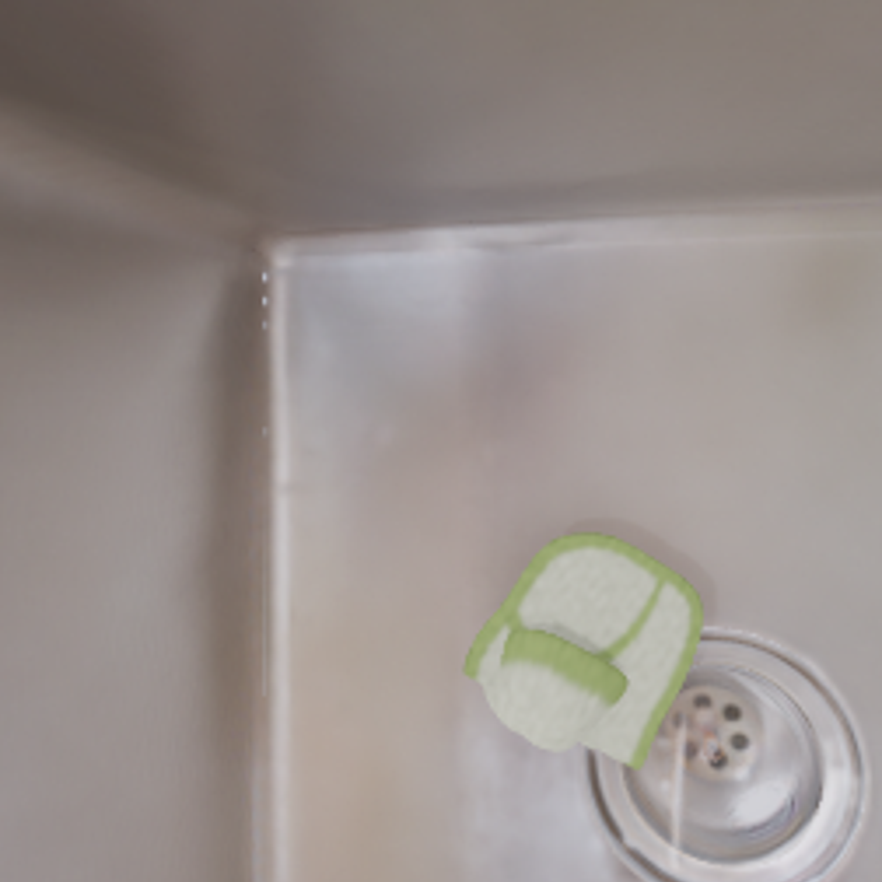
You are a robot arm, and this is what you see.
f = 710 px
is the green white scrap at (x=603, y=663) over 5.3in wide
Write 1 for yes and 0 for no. 0
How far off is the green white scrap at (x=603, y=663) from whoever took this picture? 11.1in
